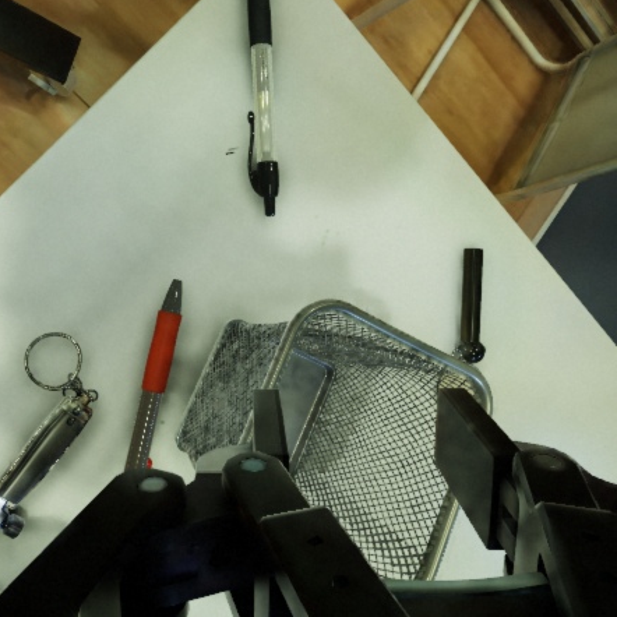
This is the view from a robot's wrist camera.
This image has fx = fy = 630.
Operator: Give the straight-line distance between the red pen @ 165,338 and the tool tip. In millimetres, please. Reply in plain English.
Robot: The gap from the gripper tips to the red pen @ 165,338 is around 152 mm.
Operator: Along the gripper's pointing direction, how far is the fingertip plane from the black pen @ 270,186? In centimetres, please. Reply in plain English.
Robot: In the pointing direction, the distance still to close between the jaws and the black pen @ 270,186 is 16.8 cm.
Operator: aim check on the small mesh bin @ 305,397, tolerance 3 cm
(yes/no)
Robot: No.
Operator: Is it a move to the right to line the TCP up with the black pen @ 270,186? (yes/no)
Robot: No.
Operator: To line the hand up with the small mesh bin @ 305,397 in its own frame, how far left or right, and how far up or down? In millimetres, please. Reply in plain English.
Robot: The alignment correction needed for the small mesh bin @ 305,397 in the gripper's own frame is 4 mm right and 62 mm down.
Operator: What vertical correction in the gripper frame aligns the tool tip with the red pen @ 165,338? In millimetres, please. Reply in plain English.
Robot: For the arm to point straight at the red pen @ 165,338, its up/down shift in the gripper frame is 19 mm down.
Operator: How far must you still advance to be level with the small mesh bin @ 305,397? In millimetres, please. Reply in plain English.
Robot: In the gripper's forward direction, the gap from the tips to the small mesh bin @ 305,397 measures 164 mm.
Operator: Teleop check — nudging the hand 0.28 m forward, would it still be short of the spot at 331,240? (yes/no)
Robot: No.
